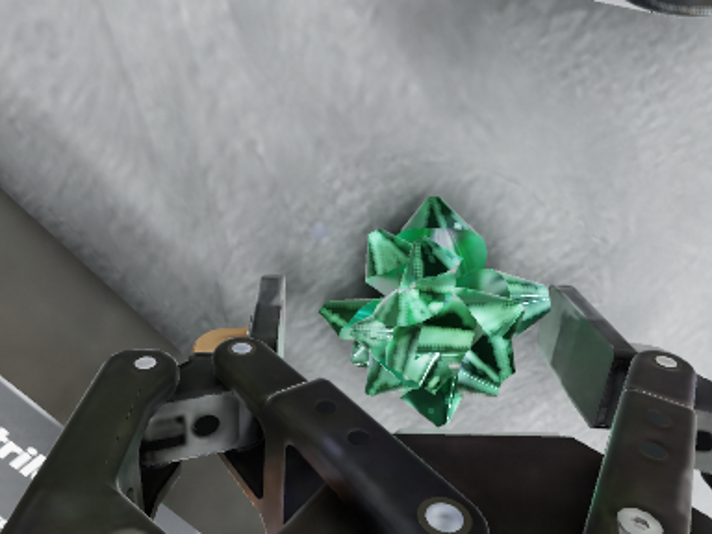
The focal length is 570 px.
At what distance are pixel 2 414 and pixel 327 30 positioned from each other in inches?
4.78

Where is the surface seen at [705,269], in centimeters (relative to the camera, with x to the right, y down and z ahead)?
(10.8, 0.1, 18.2)

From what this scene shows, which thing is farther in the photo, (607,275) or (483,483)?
(607,275)

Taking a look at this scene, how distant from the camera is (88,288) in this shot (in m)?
0.164

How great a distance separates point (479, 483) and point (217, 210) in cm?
11.2

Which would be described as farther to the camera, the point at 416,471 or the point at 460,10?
the point at 460,10

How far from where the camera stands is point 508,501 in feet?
0.283

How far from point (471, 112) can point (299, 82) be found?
4.8cm

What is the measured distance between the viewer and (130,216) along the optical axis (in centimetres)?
16.5

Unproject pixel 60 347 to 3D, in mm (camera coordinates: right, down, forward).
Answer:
(-74, 20, 140)

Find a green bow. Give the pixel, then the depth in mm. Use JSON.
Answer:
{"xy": [442, 262], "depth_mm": 159}

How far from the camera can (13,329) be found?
0.429 feet

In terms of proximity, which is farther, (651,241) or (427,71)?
(651,241)

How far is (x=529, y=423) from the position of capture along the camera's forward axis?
204 mm

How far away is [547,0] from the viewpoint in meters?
0.150

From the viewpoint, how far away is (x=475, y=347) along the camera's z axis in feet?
0.489

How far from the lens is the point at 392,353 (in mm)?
159

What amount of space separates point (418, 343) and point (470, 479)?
6.5 cm
